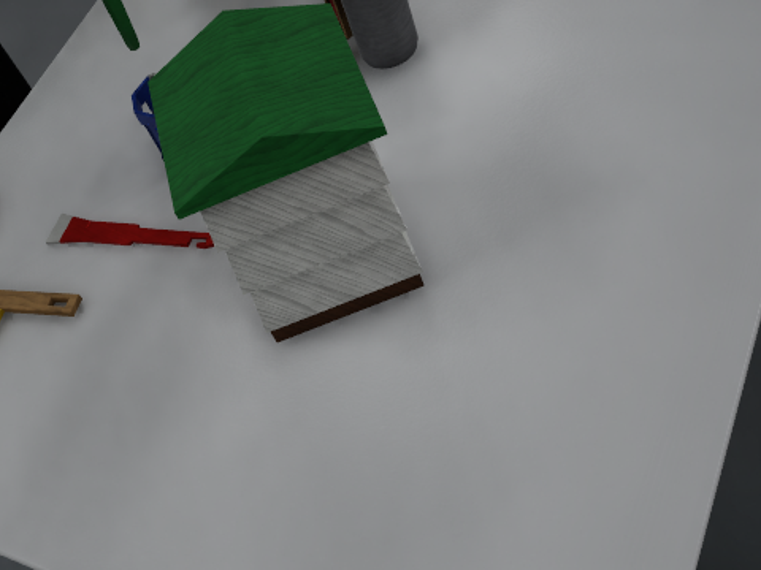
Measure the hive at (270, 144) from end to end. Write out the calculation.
Actual size ≈ 19.2 cm
Edges: (219, 12), (338, 319)
Size in the image = sqrt((338 - 219)^2 + (319 - 12)^2) = 329 px
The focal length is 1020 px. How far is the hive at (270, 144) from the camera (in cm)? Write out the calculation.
Depth = focal length * actual size / size in the image = 1020 * 19.2 / 329 = 59.5 cm
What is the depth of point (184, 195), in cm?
51.7
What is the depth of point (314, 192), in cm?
53.6
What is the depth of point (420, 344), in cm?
58.9
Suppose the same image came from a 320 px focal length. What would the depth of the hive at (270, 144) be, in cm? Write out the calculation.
Depth = focal length * actual size / size in the image = 320 * 19.2 / 329 = 18.7 cm
